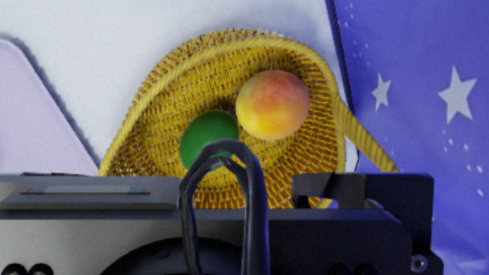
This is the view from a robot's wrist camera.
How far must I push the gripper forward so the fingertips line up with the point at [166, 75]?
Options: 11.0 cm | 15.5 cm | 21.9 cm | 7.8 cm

15.5 cm

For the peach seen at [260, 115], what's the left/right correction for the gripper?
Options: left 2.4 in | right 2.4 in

right 2.4 in

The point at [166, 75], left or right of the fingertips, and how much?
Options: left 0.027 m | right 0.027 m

left 0.027 m

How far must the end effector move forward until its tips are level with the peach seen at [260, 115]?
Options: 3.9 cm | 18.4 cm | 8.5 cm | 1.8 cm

18.4 cm

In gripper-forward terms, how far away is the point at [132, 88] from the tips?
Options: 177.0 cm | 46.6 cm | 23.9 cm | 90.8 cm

23.9 cm

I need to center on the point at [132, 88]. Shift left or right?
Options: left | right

left

